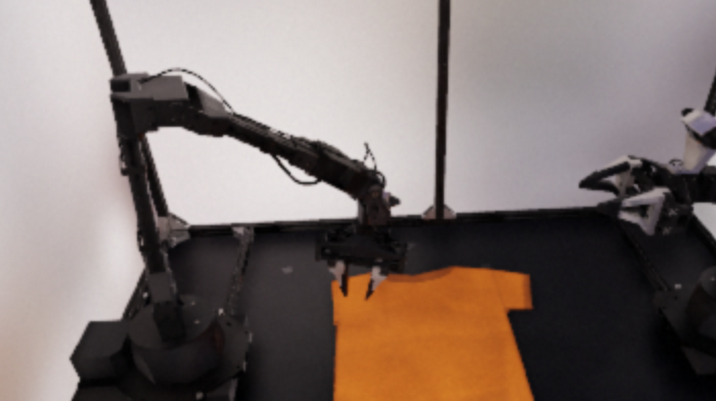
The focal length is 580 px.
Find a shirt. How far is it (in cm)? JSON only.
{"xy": [430, 350], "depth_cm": 101.3}
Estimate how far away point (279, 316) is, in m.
1.087
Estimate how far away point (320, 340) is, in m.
1.037
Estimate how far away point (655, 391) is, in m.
0.953
